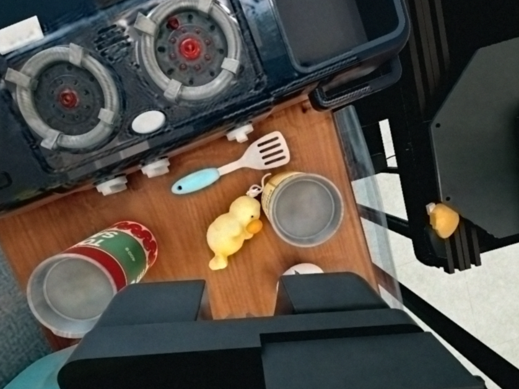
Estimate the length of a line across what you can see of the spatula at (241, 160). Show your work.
Actual size: about 12.2 cm
Endpoints: (176, 182), (286, 145)
Apparent size = sqrt((286 - 176)^2 + (182 - 145)^2) = 116 px
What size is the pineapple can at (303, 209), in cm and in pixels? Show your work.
Actual size: about 7.2 cm
Endpoints: (263, 209), (343, 209)
Apparent size = 343 - 263 = 80 px
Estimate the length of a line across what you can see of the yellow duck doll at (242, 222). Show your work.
Actual size: about 3.5 cm
Endpoints: (229, 210), (254, 233)
Apparent size = sqrt((254 - 229)^2 + (233 - 210)^2) = 34 px
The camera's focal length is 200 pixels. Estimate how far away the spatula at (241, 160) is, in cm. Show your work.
Depth = focal length * actual size / apparent size = 200 * 12.2 / 116 = 21.0 cm
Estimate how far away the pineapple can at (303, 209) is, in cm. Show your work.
Depth = focal length * actual size / apparent size = 200 * 7.2 / 80 = 18.0 cm
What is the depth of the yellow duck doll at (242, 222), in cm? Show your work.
Depth = focal length * actual size / apparent size = 200 * 3.5 / 34 = 20.6 cm
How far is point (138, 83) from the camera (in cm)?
17.2
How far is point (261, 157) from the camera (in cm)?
21.6
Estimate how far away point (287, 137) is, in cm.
22.1
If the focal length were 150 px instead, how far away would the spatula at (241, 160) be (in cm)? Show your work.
Depth = focal length * actual size / apparent size = 150 * 12.2 / 116 = 15.8 cm
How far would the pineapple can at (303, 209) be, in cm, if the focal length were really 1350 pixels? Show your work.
Depth = focal length * actual size / apparent size = 1350 * 7.2 / 80 = 121.5 cm
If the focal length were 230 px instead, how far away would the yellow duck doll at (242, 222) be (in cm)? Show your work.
Depth = focal length * actual size / apparent size = 230 * 3.5 / 34 = 23.7 cm
